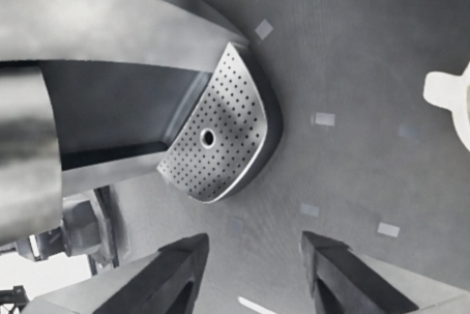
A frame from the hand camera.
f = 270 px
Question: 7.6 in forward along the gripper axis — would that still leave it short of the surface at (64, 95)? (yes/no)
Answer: No.

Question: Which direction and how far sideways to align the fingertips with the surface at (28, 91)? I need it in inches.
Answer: Left 4.9 in.

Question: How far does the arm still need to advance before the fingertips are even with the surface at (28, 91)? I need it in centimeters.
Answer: 2.0 cm.

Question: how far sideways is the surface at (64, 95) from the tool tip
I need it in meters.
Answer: Left 0.153 m.

